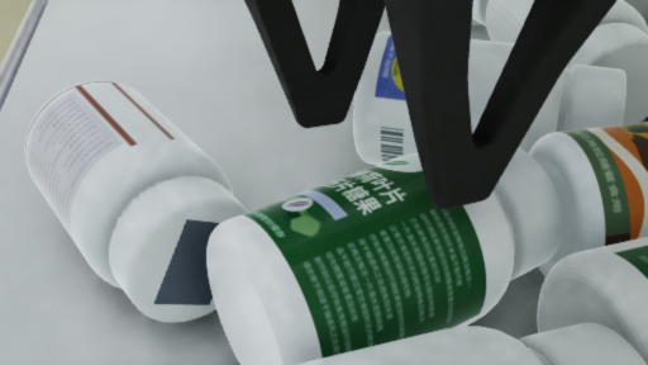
[request] Can you tell if the point at (432, 211) is closer to the camera than the point at (32, 23)? Answer yes or no.
[reply] Yes
[request] Depth order question: does the point at (122, 90) come after the point at (443, 230) going away from the camera? Answer yes or no.
[reply] Yes
[request] Based on this photo, what's the distance between the point at (432, 211) and the point at (32, 23)?
[reply] That's roughly 335mm.
[request] Which one is closer to the lens, the point at (398, 290) or the point at (237, 31), in this image?
[reply] The point at (398, 290) is nearer.
[request] How far is the point at (368, 246) from where the picture was taken?
[reply] About 168mm from the camera.
